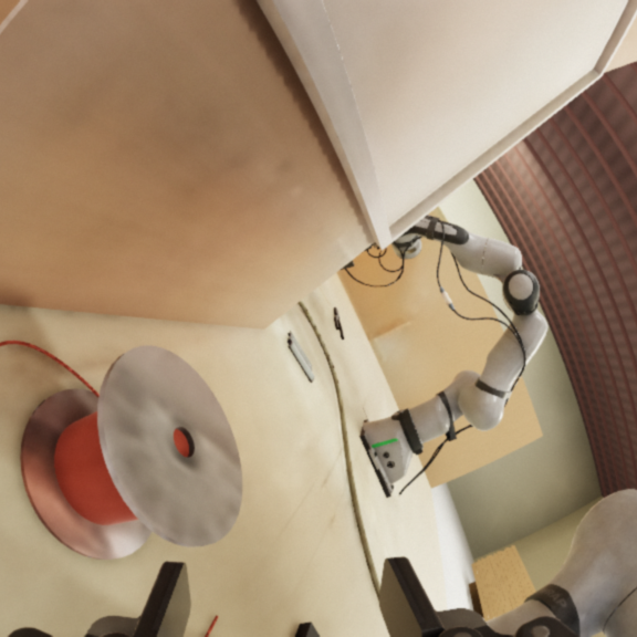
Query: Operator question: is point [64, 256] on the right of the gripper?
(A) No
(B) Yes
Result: A
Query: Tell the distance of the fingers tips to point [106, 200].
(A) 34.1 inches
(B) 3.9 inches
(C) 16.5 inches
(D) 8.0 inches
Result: D
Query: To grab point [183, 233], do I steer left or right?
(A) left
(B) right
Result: A
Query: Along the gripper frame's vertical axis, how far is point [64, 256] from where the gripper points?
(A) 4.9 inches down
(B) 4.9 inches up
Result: B
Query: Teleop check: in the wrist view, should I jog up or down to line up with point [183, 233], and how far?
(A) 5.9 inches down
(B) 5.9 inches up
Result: B
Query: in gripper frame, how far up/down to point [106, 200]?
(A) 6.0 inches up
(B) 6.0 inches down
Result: A
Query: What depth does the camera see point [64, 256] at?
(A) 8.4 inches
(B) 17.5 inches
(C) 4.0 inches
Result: A
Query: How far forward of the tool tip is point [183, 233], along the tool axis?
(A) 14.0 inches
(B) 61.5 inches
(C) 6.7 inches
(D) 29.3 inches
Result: C
